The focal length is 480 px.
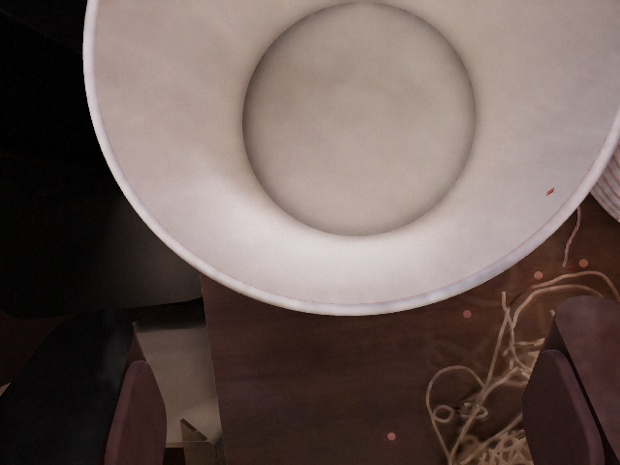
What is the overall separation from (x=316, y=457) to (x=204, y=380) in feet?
0.719

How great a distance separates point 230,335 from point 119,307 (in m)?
0.443

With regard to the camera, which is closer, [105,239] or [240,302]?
[240,302]

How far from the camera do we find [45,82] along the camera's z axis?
494 millimetres

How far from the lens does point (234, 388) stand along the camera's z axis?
0.294m

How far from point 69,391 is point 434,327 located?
0.218 metres

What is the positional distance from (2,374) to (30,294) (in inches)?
17.08

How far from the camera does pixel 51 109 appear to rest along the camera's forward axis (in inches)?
19.64

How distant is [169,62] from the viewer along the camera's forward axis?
0.195 m

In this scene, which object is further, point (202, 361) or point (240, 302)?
point (202, 361)

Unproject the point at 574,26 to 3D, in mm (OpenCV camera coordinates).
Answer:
(89, -69, 161)

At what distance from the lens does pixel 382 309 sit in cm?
14.5

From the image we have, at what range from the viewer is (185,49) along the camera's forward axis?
205 millimetres

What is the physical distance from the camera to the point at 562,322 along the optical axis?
10.9 centimetres

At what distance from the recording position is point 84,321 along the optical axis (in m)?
0.115

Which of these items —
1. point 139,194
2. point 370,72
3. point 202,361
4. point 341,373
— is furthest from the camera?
point 202,361

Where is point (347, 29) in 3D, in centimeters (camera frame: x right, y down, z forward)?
(2.1, -11.3, 26.5)

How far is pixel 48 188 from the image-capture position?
2.187ft

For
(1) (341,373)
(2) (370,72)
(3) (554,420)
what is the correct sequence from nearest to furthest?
(3) (554,420), (2) (370,72), (1) (341,373)

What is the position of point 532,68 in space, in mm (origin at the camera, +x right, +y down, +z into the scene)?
(90, -66, 193)

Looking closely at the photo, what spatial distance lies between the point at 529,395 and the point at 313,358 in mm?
181

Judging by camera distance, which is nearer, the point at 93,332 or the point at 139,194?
the point at 93,332

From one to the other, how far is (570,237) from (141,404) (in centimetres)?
24.3
